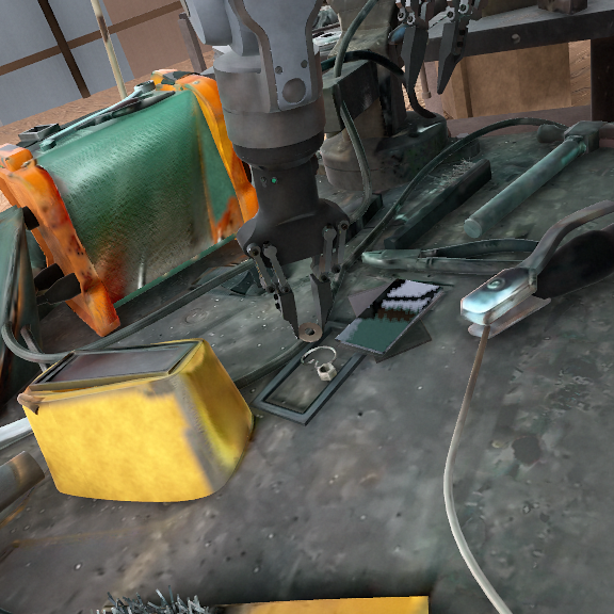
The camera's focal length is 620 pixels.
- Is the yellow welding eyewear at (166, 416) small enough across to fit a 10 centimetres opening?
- no
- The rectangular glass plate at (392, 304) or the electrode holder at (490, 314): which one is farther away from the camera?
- the rectangular glass plate
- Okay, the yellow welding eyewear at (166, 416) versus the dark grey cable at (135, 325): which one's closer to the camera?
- the yellow welding eyewear
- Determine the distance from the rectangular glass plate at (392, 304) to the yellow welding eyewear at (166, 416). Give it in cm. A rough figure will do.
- roughly 24 centimetres
